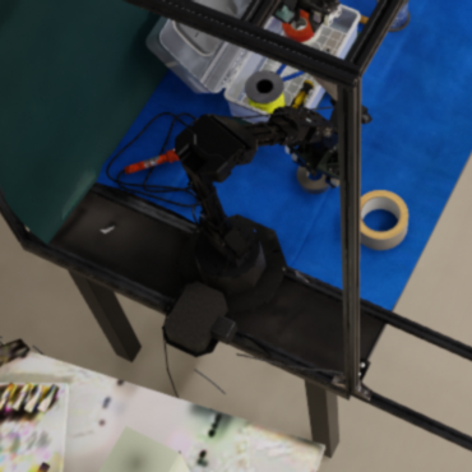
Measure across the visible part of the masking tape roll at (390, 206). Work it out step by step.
Real span ≈ 11.9 cm
Edges: (383, 249), (385, 190)
Apparent span = √((385 − 383)² + (249 − 190)²) = 59 px
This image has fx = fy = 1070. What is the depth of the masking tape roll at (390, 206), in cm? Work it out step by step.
Distance = focal length × real span / apparent span = 1070 × 11.9 / 59 = 215.8 cm
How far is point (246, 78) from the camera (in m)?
2.285
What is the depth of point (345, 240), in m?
1.416
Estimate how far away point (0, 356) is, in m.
2.065
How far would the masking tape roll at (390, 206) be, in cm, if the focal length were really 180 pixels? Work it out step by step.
Distance = focal length × real span / apparent span = 180 × 11.9 / 59 = 36.3 cm
